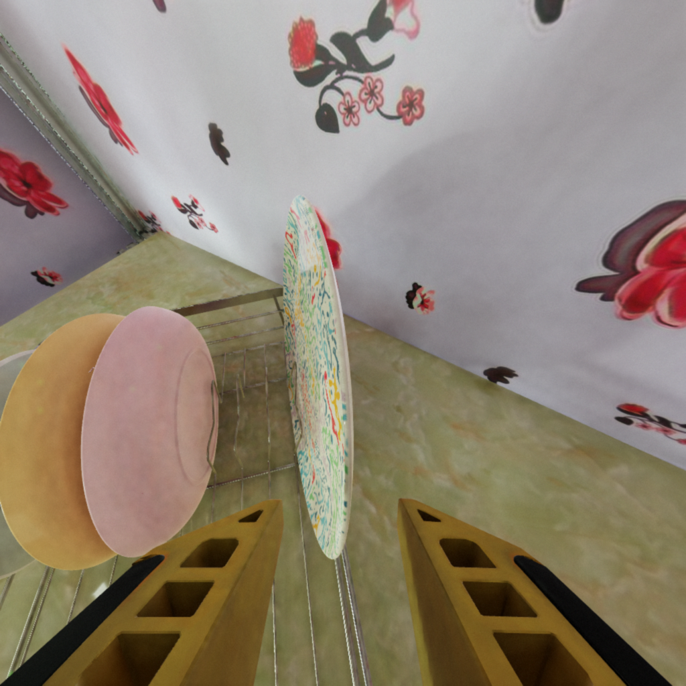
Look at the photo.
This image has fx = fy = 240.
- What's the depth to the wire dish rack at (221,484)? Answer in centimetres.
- 26 cm from the camera.
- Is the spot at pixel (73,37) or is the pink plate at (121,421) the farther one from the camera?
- Probably the spot at pixel (73,37).
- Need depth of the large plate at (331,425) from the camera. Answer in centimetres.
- The depth is 14 cm.
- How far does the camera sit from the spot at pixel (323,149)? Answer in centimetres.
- I'd say 23 cm.
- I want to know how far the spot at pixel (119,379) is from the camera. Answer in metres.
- Somewhere near 0.14 m.
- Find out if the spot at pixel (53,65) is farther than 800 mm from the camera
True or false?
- False.
